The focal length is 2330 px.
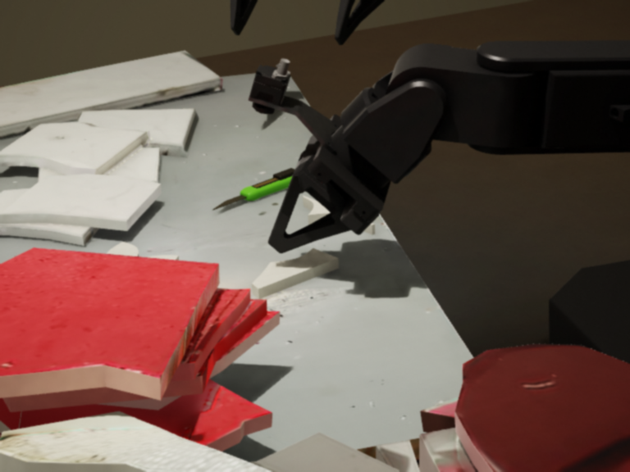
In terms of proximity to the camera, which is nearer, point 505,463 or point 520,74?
point 505,463

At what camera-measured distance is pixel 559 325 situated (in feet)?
7.93

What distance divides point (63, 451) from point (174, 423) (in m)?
0.14

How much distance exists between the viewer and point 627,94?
5.815ft

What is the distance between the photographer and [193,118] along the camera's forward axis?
7.200ft

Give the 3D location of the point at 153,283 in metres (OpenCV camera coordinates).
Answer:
(-0.114, 0.033, 1.642)

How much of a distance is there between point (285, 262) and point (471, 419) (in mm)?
527

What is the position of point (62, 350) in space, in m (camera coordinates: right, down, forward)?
(-0.167, 0.076, 1.543)

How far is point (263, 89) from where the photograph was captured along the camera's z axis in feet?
5.88

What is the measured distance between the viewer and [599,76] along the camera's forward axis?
176.0 cm

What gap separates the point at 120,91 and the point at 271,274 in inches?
18.62

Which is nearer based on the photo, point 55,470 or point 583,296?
point 55,470

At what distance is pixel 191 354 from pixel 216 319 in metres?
0.06

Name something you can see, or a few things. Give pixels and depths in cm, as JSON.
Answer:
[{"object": "white foam offcut", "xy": [261, 288], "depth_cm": 182.5}, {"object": "curved white foam block", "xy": [47, 229], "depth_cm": 195.2}]

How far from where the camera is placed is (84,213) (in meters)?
1.96

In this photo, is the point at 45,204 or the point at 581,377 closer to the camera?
the point at 581,377

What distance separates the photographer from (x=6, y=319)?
5.236ft

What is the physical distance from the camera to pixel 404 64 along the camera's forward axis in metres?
1.77
